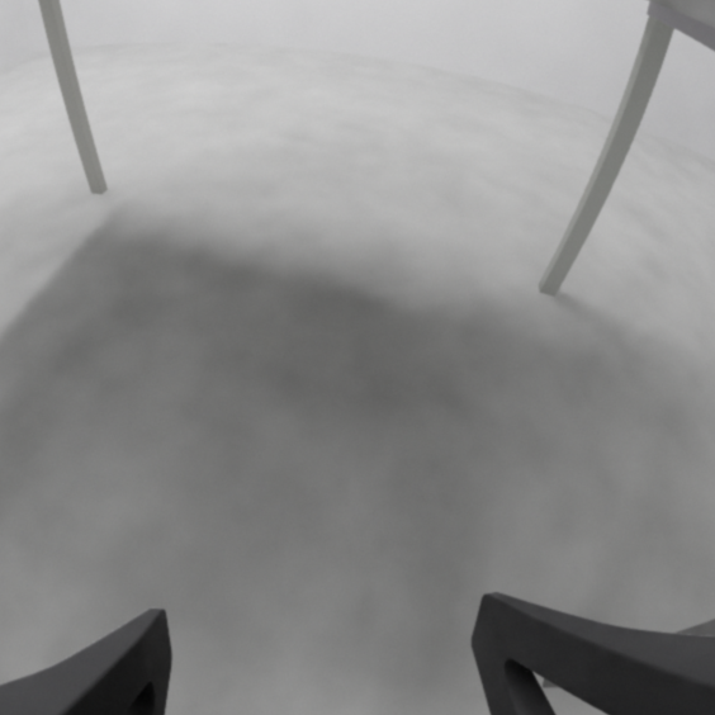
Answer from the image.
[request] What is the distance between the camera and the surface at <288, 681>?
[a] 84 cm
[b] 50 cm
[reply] b
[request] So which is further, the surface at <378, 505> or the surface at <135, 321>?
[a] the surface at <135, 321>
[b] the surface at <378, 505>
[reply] a
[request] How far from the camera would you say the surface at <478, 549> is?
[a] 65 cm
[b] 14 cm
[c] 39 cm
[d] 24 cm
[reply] a
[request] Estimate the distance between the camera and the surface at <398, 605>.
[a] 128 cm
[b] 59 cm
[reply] b
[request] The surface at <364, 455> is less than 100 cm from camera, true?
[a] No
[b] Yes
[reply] b
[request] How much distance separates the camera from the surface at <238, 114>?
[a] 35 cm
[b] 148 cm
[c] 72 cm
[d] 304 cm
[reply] b
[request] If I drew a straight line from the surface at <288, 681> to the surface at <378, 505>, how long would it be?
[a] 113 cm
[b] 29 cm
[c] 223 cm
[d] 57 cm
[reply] b
